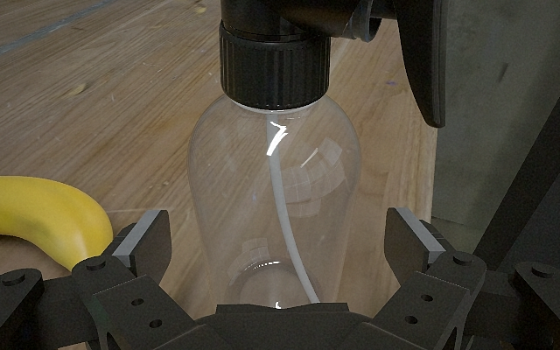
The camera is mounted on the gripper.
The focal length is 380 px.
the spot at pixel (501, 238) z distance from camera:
76.4 centimetres
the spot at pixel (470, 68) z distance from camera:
106.6 centimetres
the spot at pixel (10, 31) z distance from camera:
46.9 centimetres
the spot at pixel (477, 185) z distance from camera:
127.6 centimetres
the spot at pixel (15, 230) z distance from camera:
20.8 centimetres
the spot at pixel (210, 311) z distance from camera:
19.2 centimetres
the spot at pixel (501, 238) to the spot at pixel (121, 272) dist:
83.0 centimetres
